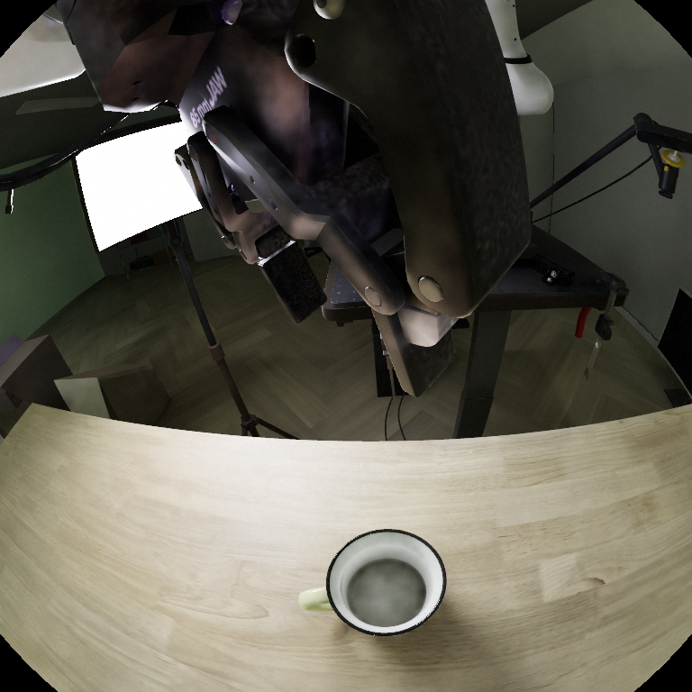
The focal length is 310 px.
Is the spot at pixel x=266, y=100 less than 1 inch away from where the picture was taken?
no
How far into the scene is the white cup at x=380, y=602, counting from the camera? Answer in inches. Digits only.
9.1
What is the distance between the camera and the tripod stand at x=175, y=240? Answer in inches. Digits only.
20.8
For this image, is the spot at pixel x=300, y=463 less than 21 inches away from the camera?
yes
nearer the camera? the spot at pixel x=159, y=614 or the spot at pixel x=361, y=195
spot at pixel x=361, y=195
